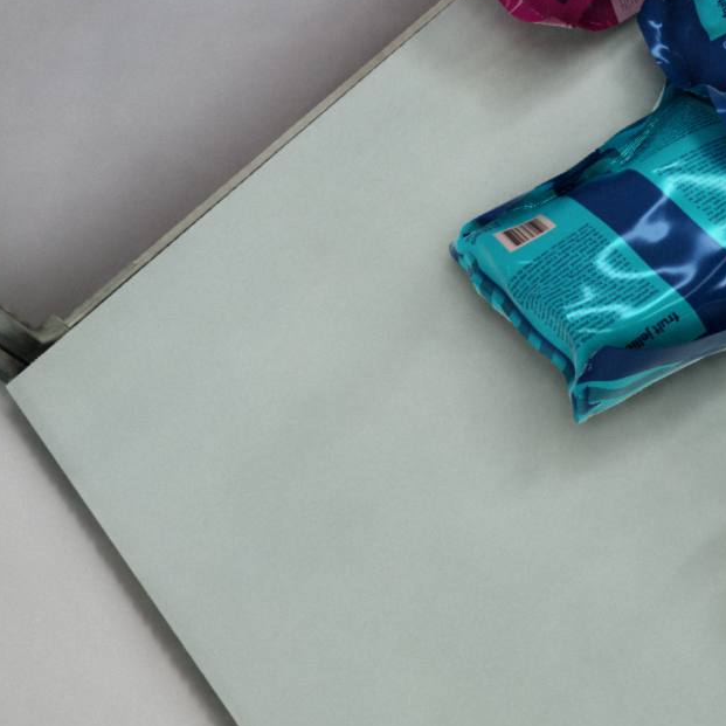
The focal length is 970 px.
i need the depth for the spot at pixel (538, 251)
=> 51.7 cm
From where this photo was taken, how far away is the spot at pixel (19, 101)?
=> 56.9 cm
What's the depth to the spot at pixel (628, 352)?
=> 45.6 cm
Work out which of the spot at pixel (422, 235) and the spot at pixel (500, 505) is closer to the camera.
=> the spot at pixel (500, 505)
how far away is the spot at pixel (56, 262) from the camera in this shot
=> 66.6 cm
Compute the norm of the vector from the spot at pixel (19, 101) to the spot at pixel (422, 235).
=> 24.5 cm
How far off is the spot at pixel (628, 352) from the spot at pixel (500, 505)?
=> 11.1 cm
